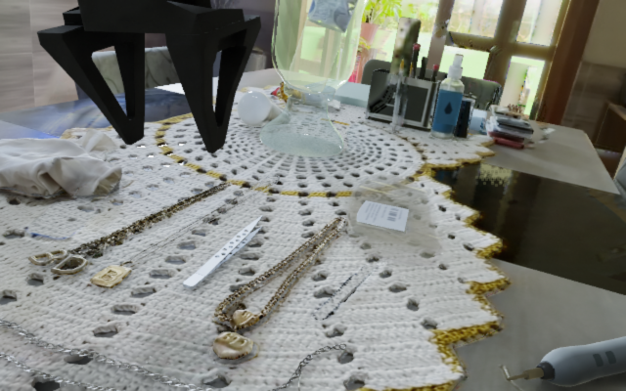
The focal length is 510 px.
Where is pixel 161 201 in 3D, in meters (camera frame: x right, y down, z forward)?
(-0.167, 0.007, 0.564)

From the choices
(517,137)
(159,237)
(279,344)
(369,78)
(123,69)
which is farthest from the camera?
(369,78)

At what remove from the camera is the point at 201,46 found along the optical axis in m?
0.243

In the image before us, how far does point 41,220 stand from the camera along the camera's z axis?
485 millimetres

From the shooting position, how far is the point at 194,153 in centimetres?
73.5

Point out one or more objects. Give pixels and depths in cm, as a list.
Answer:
- clear plastic bag [394,234]: 56.7 cm
- white cloth [52,171]: 52.0 cm
- white light bulb [256,113]: 88.6 cm
- glass vase [302,56]: 74.2 cm
- gold necklace [245,317]: 37.5 cm

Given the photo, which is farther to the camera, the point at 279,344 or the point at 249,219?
the point at 249,219

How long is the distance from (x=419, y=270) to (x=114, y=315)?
28.0 cm

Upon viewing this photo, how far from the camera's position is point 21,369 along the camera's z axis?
1.008ft

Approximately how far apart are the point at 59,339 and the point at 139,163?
0.361 meters

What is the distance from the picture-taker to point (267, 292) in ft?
1.392

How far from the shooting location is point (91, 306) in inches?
14.72

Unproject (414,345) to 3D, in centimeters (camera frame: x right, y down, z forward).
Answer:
(7.6, 11.3, 38.5)

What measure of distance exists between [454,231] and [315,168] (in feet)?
0.770

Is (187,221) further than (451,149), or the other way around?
(451,149)

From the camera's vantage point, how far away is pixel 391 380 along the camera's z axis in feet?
1.133

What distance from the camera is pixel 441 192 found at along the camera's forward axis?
0.734 metres

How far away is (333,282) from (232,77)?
0.225 m
